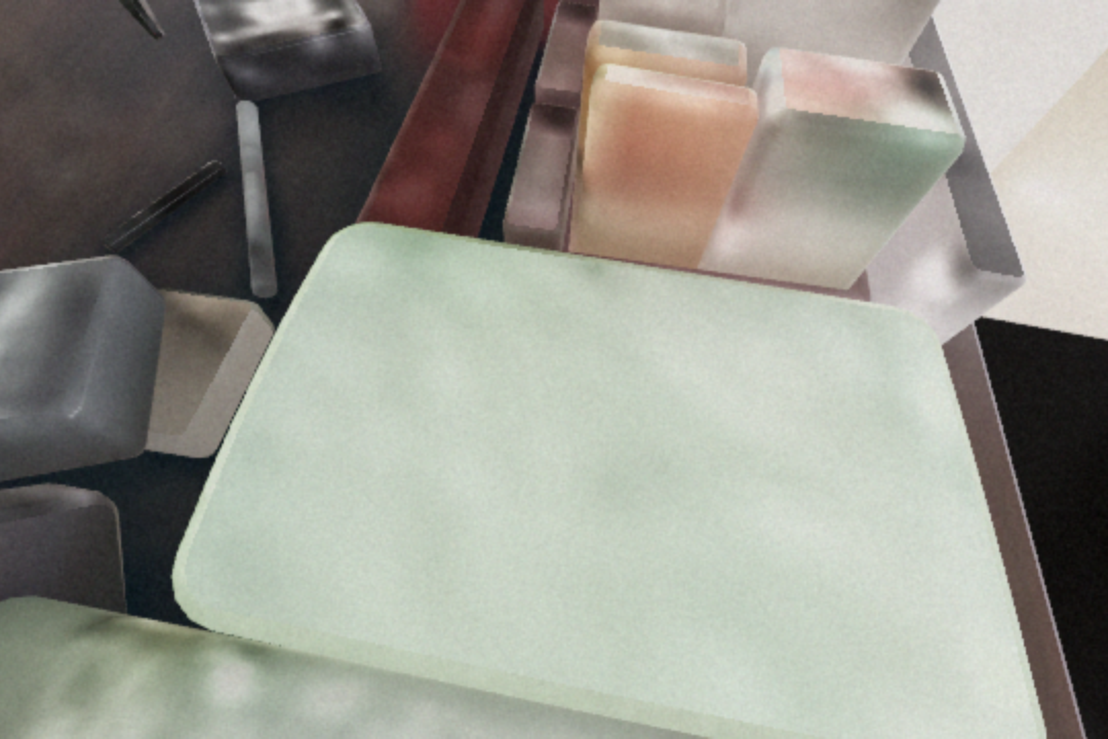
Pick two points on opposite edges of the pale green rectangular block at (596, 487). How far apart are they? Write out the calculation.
Real size ≈ 13.7 cm
Edge pixels: (230, 428), (1001, 554)
Size in the image = √((1001 − 230)² + (554 − 428)²) = 781 px
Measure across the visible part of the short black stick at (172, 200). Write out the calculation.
Real size ≈ 4.2 cm
Edge pixels: (106, 247), (221, 166)
Size in the image = √((221 − 106)² + (247 − 166)²) = 141 px
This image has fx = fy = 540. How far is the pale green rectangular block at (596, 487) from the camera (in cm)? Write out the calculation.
Depth = focal length × real size ÷ size in the image = 540 × 13.7 ÷ 781 = 9.5 cm
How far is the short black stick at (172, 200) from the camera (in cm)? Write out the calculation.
Depth = focal length × real size ÷ size in the image = 540 × 4.2 ÷ 141 = 16.1 cm
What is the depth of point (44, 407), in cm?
10.1
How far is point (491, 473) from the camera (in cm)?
9.5
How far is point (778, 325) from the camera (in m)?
0.115
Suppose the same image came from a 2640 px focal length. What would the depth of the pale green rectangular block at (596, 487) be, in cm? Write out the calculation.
Depth = focal length × real size ÷ size in the image = 2640 × 13.7 ÷ 781 = 46.3 cm
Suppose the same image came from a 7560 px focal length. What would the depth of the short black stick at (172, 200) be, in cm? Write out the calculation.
Depth = focal length × real size ÷ size in the image = 7560 × 4.2 ÷ 141 = 225.2 cm
